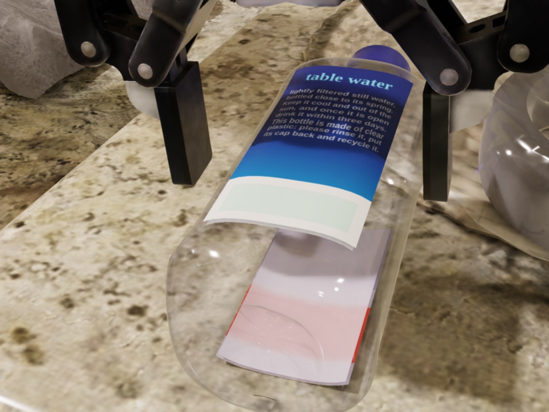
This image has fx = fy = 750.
What depth does the camera see the point at (x=493, y=32) at? Give it in m. Format: JSON
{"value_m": 0.200}
How far does the camera sit from the point at (x=434, y=278)? Give it in m. Format: JSON
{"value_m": 0.275}
What's the depth of the point at (x=10, y=152) in this frame? Give it in m. Format: JSON
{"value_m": 0.575}
